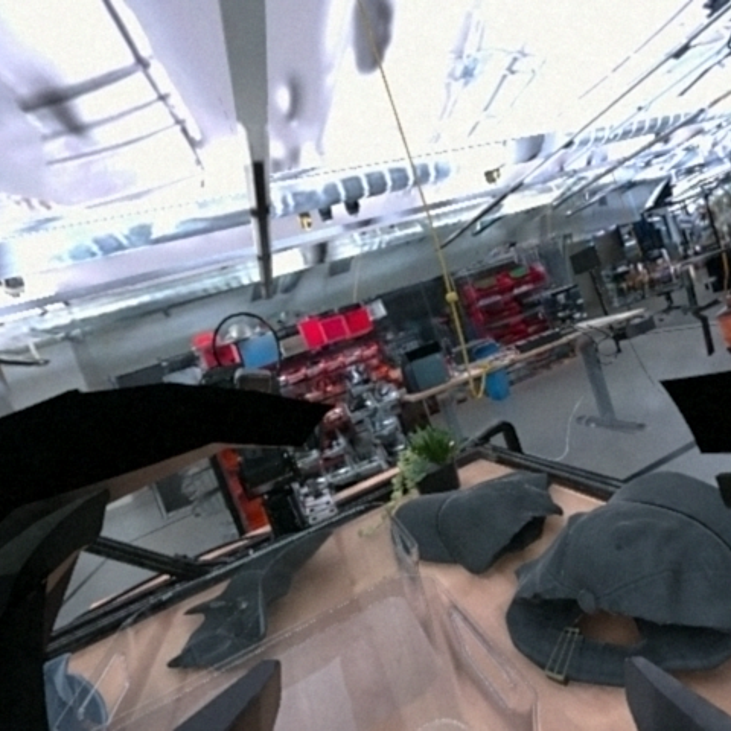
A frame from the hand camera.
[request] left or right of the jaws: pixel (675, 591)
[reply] Right, that's it.
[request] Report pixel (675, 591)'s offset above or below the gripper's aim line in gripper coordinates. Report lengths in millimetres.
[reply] The up/down offset of pixel (675, 591) from the tool axis, in gripper coordinates, is 77 mm down.
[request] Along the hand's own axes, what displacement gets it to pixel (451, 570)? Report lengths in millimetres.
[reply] The gripper should go 24 mm right, 157 mm down and 370 mm forward.
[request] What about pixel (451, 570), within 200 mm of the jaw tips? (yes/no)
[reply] no
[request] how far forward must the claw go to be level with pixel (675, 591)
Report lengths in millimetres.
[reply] Approximately 182 mm.
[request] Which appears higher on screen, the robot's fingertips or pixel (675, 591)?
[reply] In the shot, pixel (675, 591) appears higher than the robot's fingertips.
